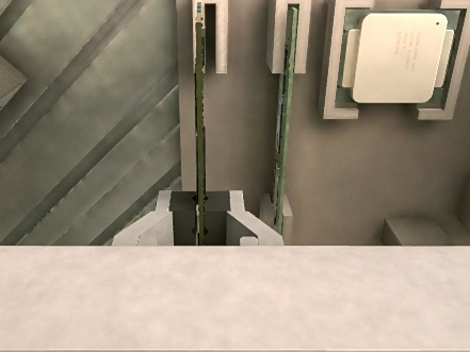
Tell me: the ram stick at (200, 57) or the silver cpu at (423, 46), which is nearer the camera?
the ram stick
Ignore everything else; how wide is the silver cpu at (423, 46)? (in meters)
approximately 0.052 meters
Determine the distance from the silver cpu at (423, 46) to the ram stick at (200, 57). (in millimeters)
approximately 131 millimeters
